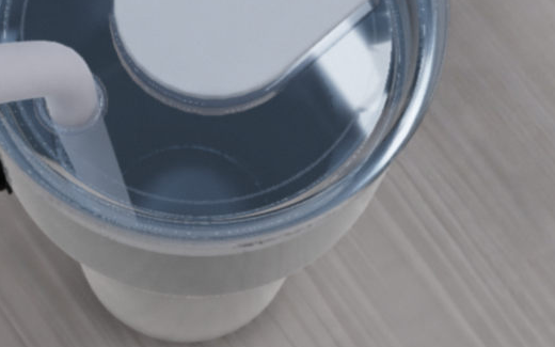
- the spot at (x=219, y=98) camera distance: 24.5 cm
- the spot at (x=285, y=41) z-depth: 24.8 cm
- the spot at (x=51, y=68) distance from viewpoint: 22.0 cm
- dist the spot at (x=42, y=225) to the spot at (x=50, y=64): 6.8 cm
- distance the spot at (x=41, y=63) to the spot at (x=51, y=68): 0.3 cm
- the spot at (x=238, y=304) distance from lens: 36.3 cm
- camera depth of the spot at (x=50, y=64): 21.9 cm
